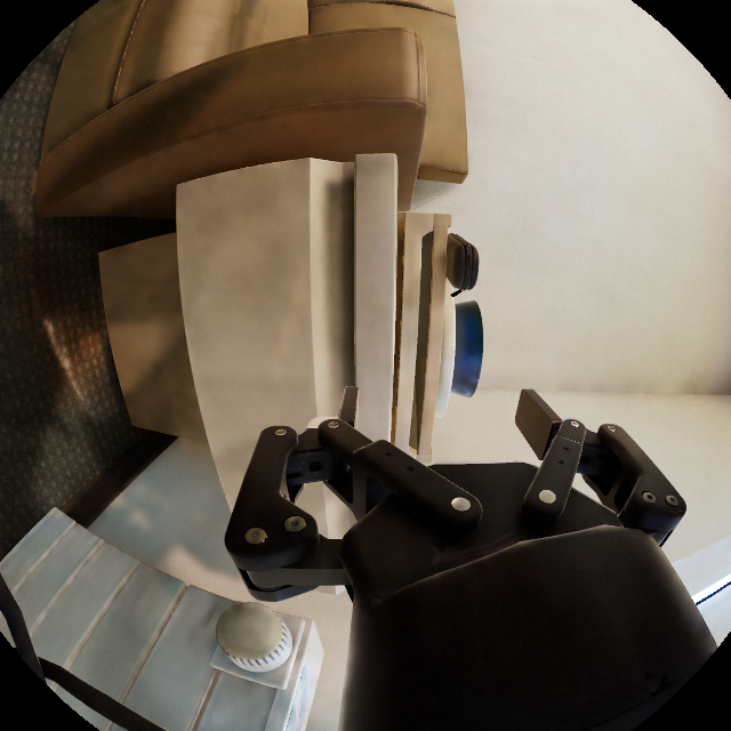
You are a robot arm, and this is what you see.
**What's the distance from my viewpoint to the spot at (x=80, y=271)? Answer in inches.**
18 inches, roughly.

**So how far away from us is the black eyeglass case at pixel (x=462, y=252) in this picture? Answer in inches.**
Maybe 13 inches.

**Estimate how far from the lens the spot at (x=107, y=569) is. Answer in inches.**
9 inches from the camera.

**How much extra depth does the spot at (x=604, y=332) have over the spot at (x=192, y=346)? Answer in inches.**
29 inches.

